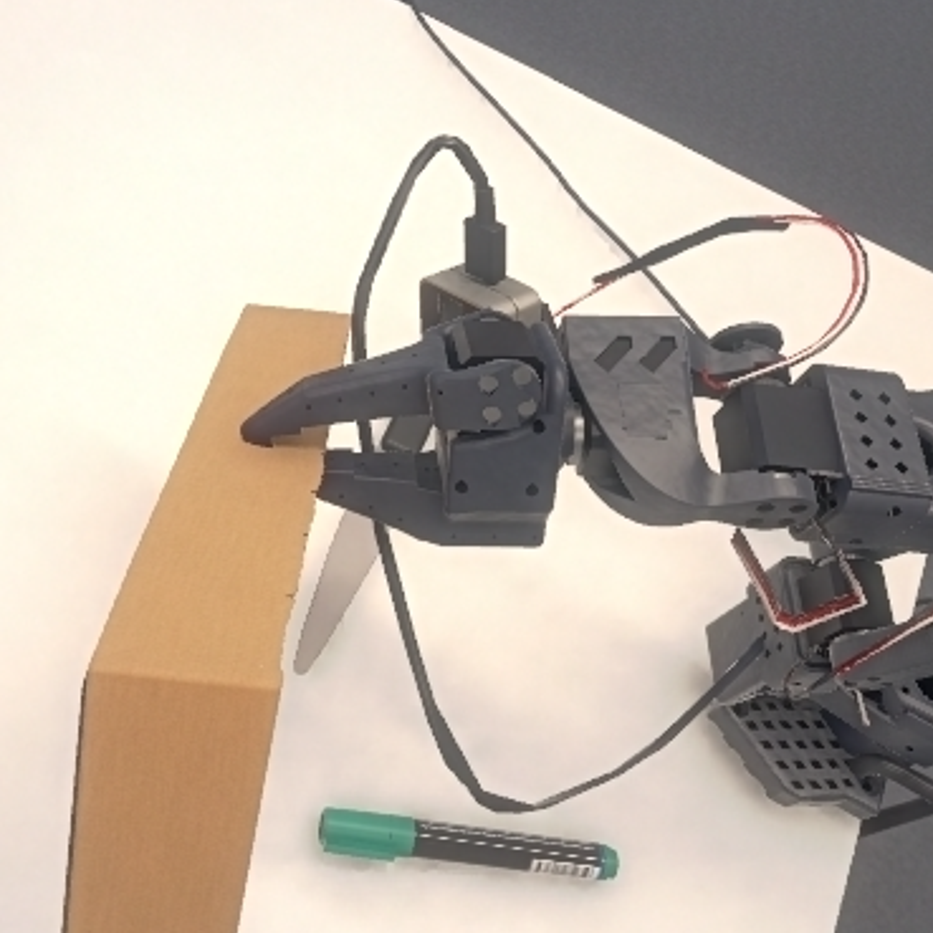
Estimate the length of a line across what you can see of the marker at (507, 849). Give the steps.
Actual size ≈ 9.5 cm
Endpoints: (414, 838), (619, 863)
Size in the image = sqrt((619 - 414)^2 + (863 - 838)^2) = 207 px
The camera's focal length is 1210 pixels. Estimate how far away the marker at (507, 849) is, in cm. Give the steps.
Depth = focal length * actual size / size in the image = 1210 * 9.5 / 207 = 55.5 cm
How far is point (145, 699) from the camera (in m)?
0.27
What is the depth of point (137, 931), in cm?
30.1
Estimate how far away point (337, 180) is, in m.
0.71
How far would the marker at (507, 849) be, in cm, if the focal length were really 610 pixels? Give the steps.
Depth = focal length * actual size / size in the image = 610 * 9.5 / 207 = 28.0 cm
